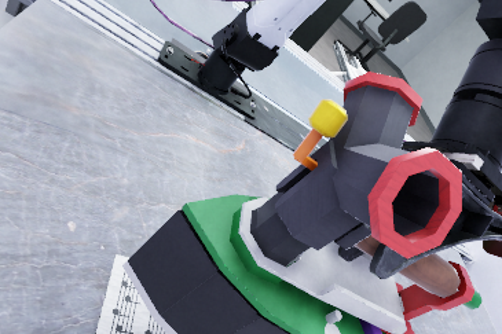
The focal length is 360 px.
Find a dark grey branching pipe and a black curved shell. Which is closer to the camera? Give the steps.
Dark grey branching pipe: at (336, 194), depth ≈ 19.4 cm
Black curved shell: at (169, 293), depth ≈ 24.9 cm
Compare the depths: 19.4 < 24.9
Closer: dark grey branching pipe
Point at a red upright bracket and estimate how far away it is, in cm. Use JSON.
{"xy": [416, 303], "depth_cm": 30.6}
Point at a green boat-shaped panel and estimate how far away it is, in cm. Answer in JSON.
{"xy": [304, 311], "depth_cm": 24.7}
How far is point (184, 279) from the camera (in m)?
0.239
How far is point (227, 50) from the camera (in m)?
0.583
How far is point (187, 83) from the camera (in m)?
0.622
